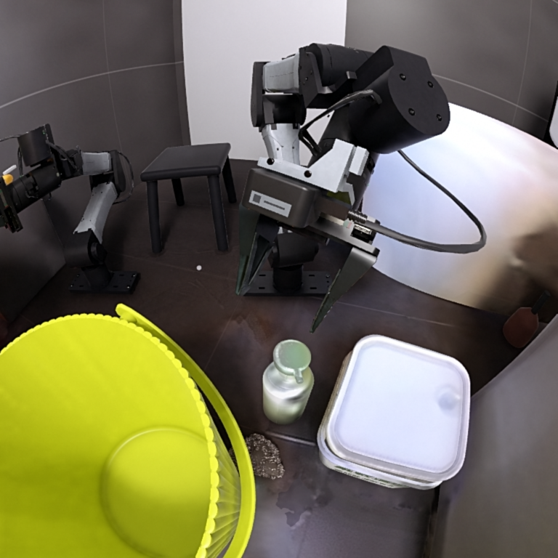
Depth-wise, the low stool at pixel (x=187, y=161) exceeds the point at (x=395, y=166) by 6.1 in.
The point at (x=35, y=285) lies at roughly 22.2 in from the camera.
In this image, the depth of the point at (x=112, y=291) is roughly 22.4 in.
